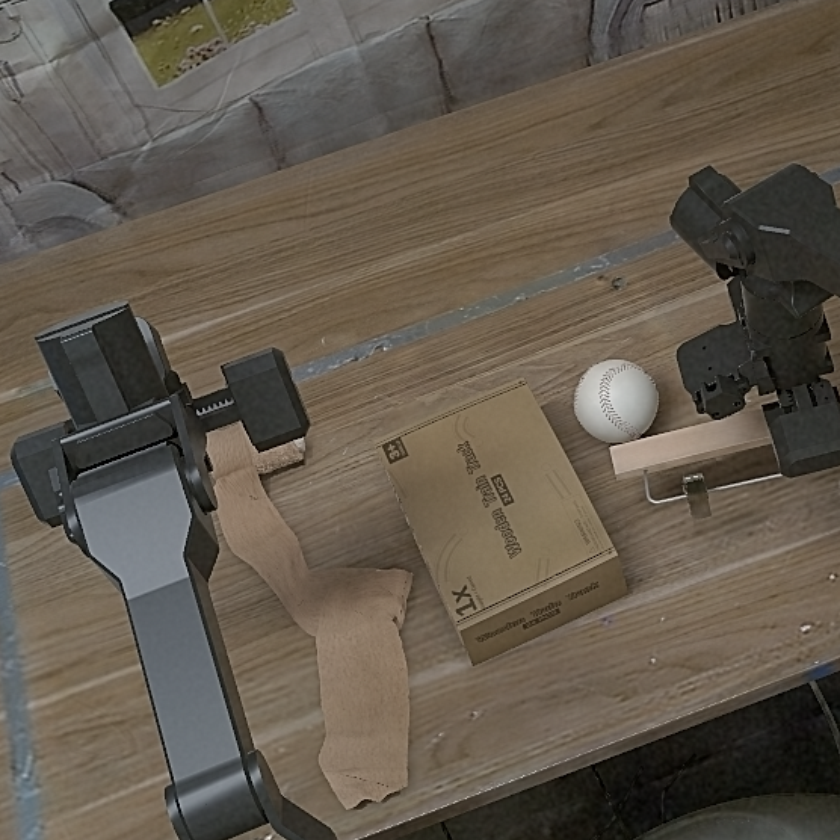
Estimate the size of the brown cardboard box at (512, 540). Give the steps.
Real size ~ 21.5 cm
Endpoints: (451, 405), (553, 629)
Size in the image = sqrt((553 - 451)**2 + (629 - 405)**2) = 246 px
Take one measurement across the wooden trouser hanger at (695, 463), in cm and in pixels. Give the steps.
Real size ~ 7.7 cm
Endpoints: (686, 427), (709, 516)
Size in the image = sqrt((709 - 686)**2 + (516 - 427)**2) = 92 px
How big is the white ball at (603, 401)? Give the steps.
Real size ~ 7.3 cm
Endpoints: (574, 401), (658, 401)
Size in the image = 658 - 574 = 84 px
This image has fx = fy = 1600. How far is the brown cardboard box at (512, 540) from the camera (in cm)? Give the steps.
Distance = focal length * real size / size in the image = 1600 * 21.5 / 246 = 139.8 cm
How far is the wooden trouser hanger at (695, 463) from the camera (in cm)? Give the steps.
Distance = focal length * real size / size in the image = 1600 * 7.7 / 92 = 133.9 cm
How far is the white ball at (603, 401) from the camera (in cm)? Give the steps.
Distance = focal length * real size / size in the image = 1600 * 7.3 / 84 = 139.0 cm
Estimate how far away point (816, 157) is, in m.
1.57
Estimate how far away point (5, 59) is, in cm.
138.5
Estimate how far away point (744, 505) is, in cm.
136.4
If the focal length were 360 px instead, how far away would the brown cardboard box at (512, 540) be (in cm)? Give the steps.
Distance = focal length * real size / size in the image = 360 * 21.5 / 246 = 31.5 cm
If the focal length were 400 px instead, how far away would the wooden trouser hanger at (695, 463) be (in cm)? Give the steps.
Distance = focal length * real size / size in the image = 400 * 7.7 / 92 = 33.5 cm
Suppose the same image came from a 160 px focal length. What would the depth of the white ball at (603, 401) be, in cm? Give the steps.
Distance = focal length * real size / size in the image = 160 * 7.3 / 84 = 13.9 cm
